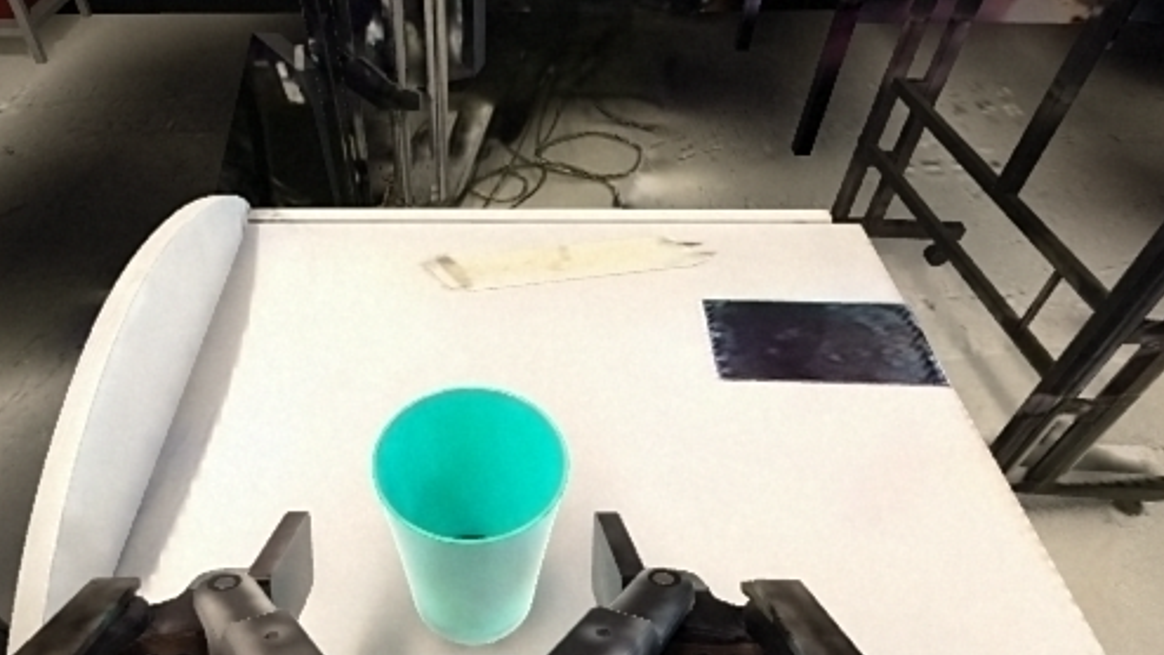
The physical width of the teal cup near (491,446) comes out to 4.4 cm.
The Euclidean distance from the teal cup near (491,446) to the white panel near (97,493) measures 12.2 cm.
The distance from the camera to the white panel near (97,493) is 22.9 cm.
The picture puts the teal cup near (491,446) at a depth of 21.5 cm.
